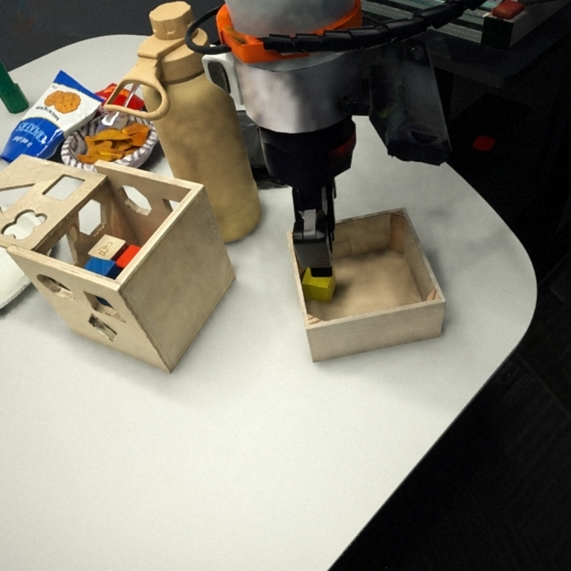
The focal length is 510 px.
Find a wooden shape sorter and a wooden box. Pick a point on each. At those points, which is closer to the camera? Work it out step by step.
Wooden shape sorter: pixel (152, 310), depth ≈ 46.8 cm
Wooden box: pixel (397, 302), depth ≈ 53.8 cm
Compare the depths: 46.8 < 53.8
Answer: wooden shape sorter
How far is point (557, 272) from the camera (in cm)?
142.9
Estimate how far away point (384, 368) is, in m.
0.497
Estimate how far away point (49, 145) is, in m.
0.766
